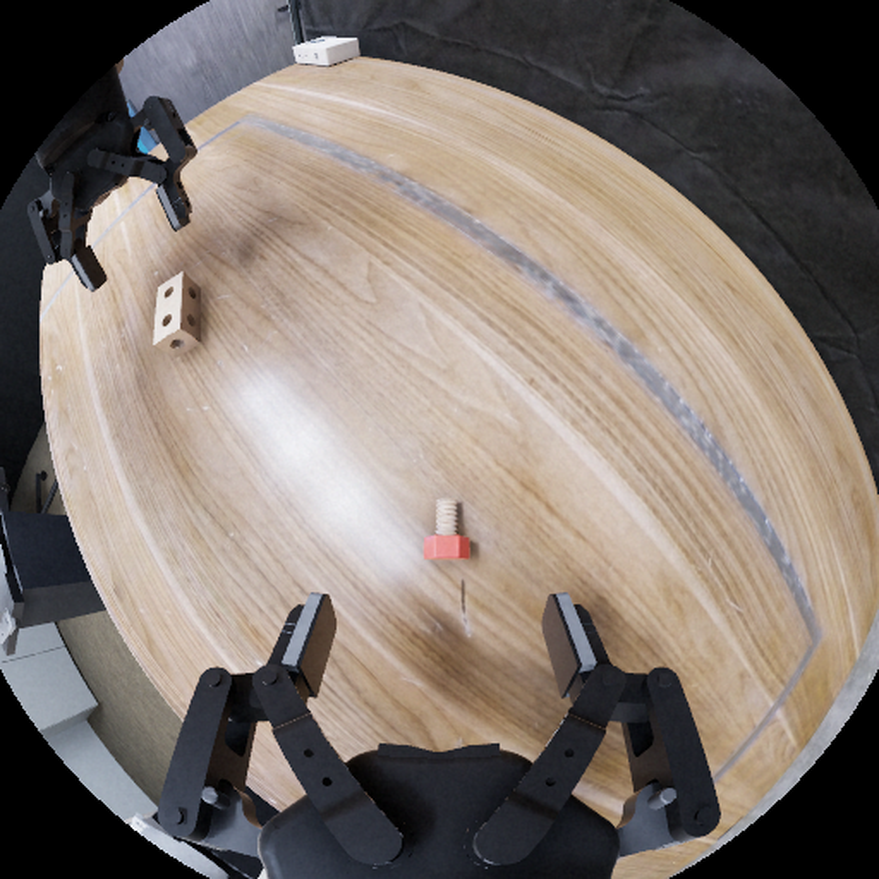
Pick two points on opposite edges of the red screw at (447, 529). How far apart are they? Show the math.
Physical size ≈ 3.4 cm
Endpoints: (447, 497), (447, 559)
Size in pixels = 559 − 497 = 62 px
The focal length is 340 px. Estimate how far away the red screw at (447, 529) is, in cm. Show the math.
Depth = focal length × physical size ÷ size in pixels = 340 × 3.4 ÷ 62 = 18.6 cm
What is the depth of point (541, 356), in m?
0.214
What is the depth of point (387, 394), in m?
0.210
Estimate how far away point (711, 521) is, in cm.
19.1
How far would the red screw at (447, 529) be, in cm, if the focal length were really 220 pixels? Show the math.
Depth = focal length × physical size ÷ size in pixels = 220 × 3.4 ÷ 62 = 12.1 cm
